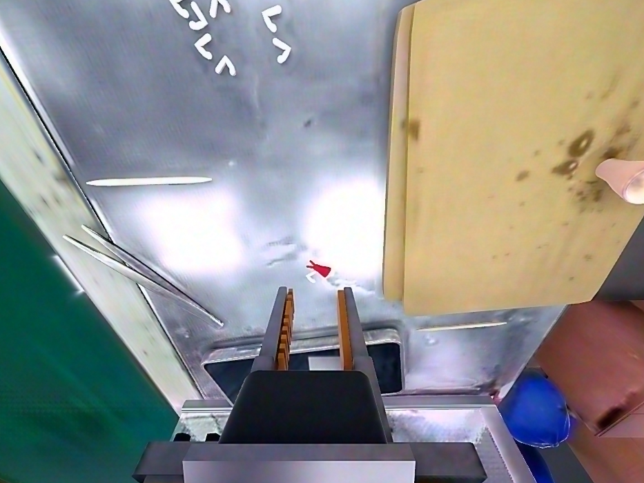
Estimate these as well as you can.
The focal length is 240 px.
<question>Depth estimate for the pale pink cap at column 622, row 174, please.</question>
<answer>9.6 centimeters</answer>
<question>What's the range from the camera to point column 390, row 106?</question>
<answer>10.6 centimeters</answer>
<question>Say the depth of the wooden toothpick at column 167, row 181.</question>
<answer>12.4 centimeters</answer>
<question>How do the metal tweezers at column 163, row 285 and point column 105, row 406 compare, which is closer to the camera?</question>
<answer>the metal tweezers at column 163, row 285</answer>
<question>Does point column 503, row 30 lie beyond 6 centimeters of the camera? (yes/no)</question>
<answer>yes</answer>
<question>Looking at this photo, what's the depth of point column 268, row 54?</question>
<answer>9.8 centimeters</answer>
